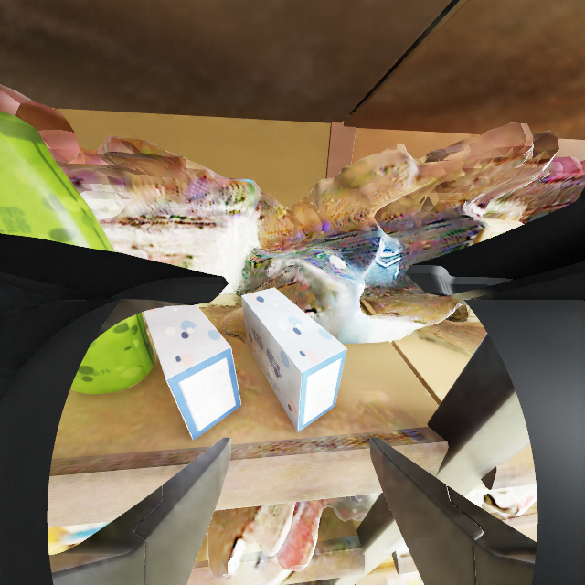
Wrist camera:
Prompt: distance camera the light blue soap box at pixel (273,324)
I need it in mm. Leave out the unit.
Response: 135

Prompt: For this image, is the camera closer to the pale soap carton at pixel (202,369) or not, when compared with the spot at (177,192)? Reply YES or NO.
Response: YES

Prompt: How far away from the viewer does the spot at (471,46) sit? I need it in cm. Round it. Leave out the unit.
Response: 16

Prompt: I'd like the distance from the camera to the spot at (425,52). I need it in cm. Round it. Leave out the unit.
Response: 17

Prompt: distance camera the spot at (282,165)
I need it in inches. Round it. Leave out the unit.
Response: 15

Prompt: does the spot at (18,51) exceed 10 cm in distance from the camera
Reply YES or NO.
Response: YES

